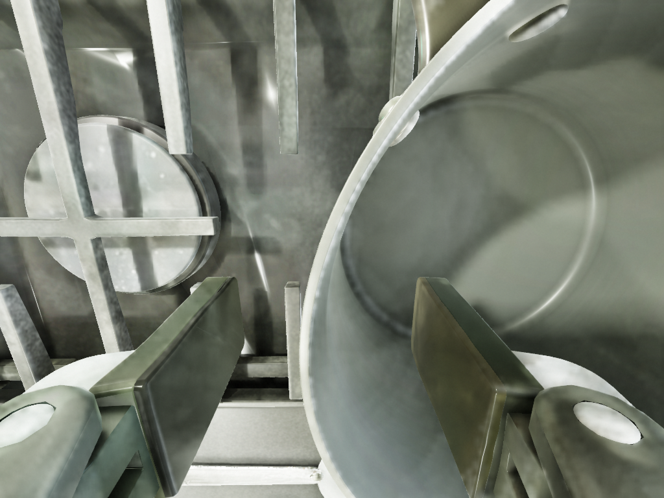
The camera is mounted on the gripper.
(1) Is the stove grate at pixel (49, 92) at less than 300 millimeters from the camera? Format: JSON
Solution: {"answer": true}
(2) From the camera, how far is the spot at (383, 28), in mm? Format: JSON
Solution: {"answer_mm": 178}
(3) Please tell me the depth of the spot at (33, 198) as seen from the camera. Give it in mm. Format: JSON
Solution: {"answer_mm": 191}
(4) Measure the stove grate at pixel (49, 92) to the spot at (33, 198), straight line. Give it in mm. Format: JSON
Solution: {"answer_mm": 84}
(5) From where this photo was taken, how far away is the spot at (364, 425), in mm? Format: JSON
Solution: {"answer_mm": 97}
